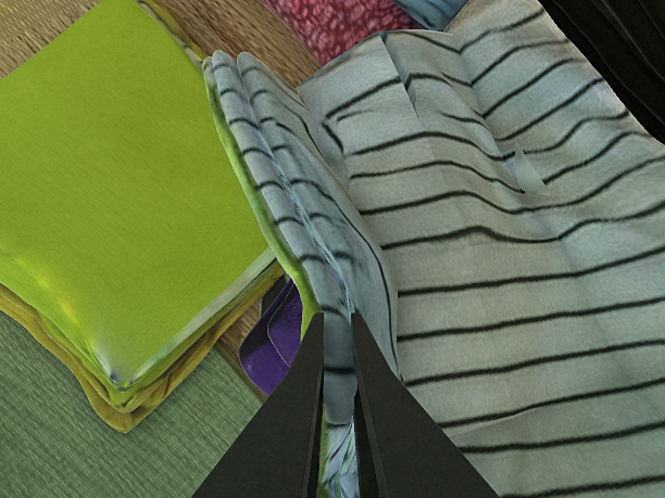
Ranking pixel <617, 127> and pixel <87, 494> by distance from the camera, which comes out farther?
pixel <87, 494>
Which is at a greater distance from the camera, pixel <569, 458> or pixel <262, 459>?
pixel <569, 458>
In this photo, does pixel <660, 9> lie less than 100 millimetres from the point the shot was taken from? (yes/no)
no
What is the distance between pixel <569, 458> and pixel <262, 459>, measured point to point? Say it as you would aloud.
one hundred sixty millimetres
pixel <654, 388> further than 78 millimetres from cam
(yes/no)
yes
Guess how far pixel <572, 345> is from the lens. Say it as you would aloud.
one hundred ninety-eight millimetres
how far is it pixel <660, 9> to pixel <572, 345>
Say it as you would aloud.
two hundred twenty-eight millimetres
